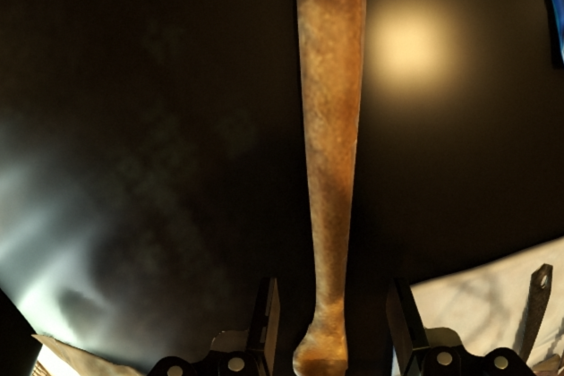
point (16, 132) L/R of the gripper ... left
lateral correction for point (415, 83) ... right
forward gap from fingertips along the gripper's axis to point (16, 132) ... 2.8 centimetres
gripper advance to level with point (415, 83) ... 2.6 centimetres
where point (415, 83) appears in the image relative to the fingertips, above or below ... above
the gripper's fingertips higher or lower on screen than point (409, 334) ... higher
